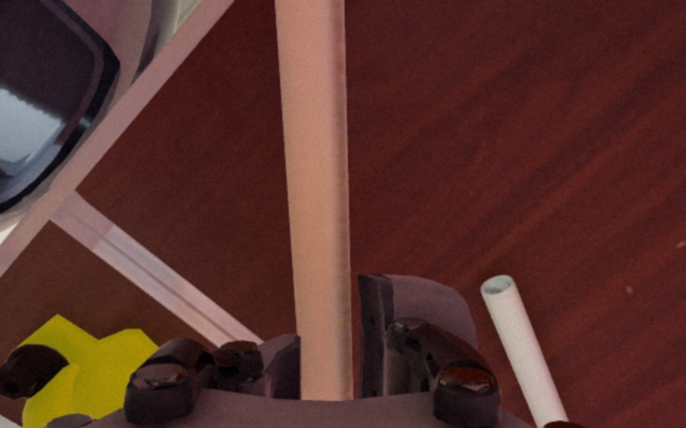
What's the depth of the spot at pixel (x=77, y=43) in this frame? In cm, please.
62.3 cm

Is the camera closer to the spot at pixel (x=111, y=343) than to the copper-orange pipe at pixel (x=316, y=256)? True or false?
false

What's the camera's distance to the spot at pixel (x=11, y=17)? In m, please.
0.613 m

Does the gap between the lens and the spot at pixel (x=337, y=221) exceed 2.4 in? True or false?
true

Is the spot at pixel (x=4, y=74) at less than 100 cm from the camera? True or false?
true

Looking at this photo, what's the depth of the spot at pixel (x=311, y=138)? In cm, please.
12.7 cm

